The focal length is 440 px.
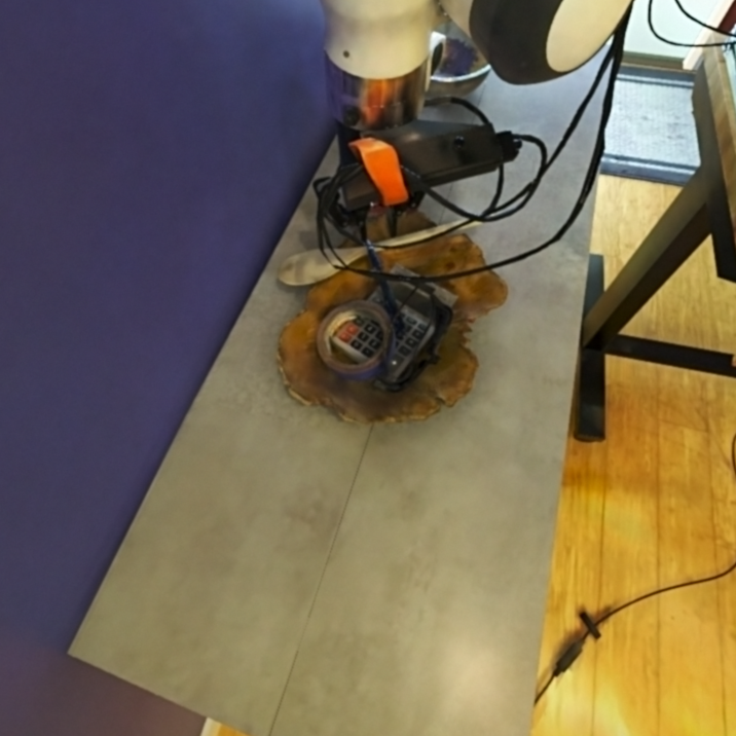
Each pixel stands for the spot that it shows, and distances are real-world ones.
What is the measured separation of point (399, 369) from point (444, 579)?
22.8cm

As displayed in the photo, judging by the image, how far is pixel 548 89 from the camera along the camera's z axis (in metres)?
0.797

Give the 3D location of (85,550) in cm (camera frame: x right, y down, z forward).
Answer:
(-27.2, 17.3, 43.6)

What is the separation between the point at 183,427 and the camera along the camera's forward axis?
545mm

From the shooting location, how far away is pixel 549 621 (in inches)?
43.66

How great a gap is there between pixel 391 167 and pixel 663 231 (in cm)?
82.7

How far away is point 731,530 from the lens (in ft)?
3.871

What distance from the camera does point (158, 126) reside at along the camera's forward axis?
0.374m

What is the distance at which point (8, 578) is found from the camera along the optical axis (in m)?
0.354

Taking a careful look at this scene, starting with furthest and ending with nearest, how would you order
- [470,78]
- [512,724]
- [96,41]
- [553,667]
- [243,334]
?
[553,667], [470,78], [243,334], [512,724], [96,41]

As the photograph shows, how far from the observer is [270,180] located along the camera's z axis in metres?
0.605

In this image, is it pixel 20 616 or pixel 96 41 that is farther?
pixel 20 616

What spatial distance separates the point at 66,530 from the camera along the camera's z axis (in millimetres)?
402

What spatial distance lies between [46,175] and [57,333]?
0.113 metres

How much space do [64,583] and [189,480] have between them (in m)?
0.142

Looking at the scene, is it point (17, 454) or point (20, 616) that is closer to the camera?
point (17, 454)

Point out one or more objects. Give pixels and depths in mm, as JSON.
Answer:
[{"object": "blue tape roll", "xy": [324, 351], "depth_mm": 528}]

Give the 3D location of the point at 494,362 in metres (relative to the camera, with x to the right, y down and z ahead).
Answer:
(0.161, -0.010, 0.569)
